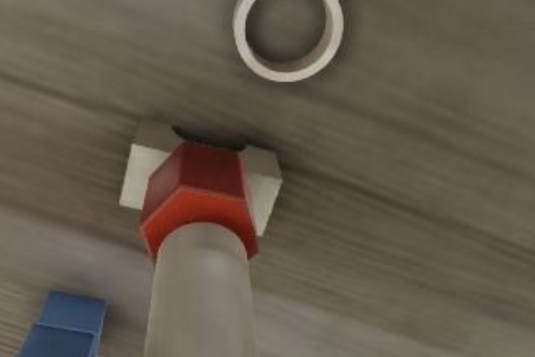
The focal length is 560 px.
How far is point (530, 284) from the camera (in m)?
0.282
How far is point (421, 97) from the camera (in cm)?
23.7
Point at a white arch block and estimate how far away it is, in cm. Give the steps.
Pixel: (139, 167)
Edges: (133, 207), (164, 124)
Apparent span = sqrt((164 - 133)**2 + (207 - 124)**2) = 89 px
True span ~ 3.8 cm
Depth = focal length * true span / apparent span = 560 * 3.8 / 89 = 23.9 cm
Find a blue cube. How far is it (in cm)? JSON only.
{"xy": [69, 316], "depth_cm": 27.0}
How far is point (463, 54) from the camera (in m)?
0.228
